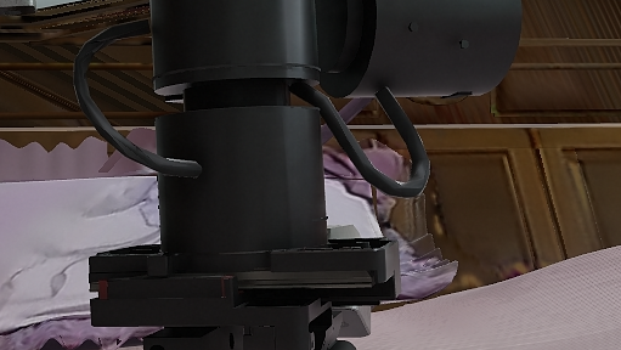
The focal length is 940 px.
Is the camera closer to the spot at (40, 196) than to the spot at (348, 317)? Return a boolean.

False

Could you estimate how far the spot at (370, 288) is from the camera, in meters? Number only.

0.308

Find the distance between the spot at (277, 11) and the camera. Use meters. Number only.

0.301

What's the distance to the spot at (495, 1) from the camera position, in meters? Number only.

0.337

Find out if the spot at (373, 242) is farther than 0.5 m from the camera
Return a boolean.

False

In this picture, how far from the camera is the spot at (171, 78), in meters? Number only.

0.304

Distance from the spot at (370, 288) to the spot at (277, 11), in meters? Number only.

0.093

